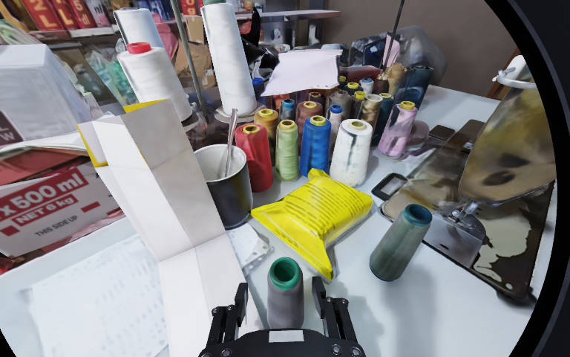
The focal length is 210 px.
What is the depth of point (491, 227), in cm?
30.7
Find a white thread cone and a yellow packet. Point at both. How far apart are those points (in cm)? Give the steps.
White thread cone: pixel (155, 68), depth ≈ 29.9 cm
Yellow packet: pixel (306, 221), depth ≈ 25.9 cm
Offset across the image ≈ 29.4 cm
Depth offset = 29.9 − 25.9 = 4.0 cm
Total distance = √(offset across the image² + depth offset²) = √(29.4² + 4.0²) = 29.7 cm
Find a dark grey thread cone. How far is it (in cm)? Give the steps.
Location: (288, 290)
Edge pixels: (267, 292), (303, 292)
Apparent span = 303 − 267 = 36 px
True span ≈ 2.8 cm
Distance from the camera = focal length × true span / apparent span = 210 × 2.8 / 36 = 16.3 cm
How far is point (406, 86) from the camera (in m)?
0.557
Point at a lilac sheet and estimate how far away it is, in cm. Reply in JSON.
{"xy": [300, 74], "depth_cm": 42.7}
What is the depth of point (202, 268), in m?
0.250
